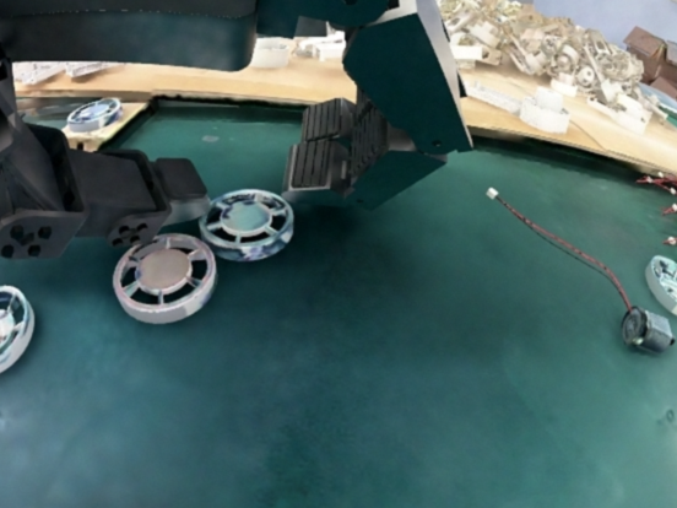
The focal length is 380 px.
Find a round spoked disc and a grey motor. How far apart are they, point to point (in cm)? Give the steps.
Round spoked disc: at (245, 222), depth ≈ 15.0 cm
Grey motor: at (650, 334), depth ≈ 10.1 cm
Gap across the image ≈ 16.9 cm
Depth gap = 15.0 - 10.1 = 4.9 cm
Distance = sqrt(gap across the image^2 + depth gap^2) = sqrt(16.9^2 + 4.9^2) = 17.6 cm
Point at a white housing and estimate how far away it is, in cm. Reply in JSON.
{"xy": [627, 122], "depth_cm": 29.7}
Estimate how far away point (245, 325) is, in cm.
12.2
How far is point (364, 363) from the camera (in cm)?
11.2
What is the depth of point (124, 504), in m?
0.075
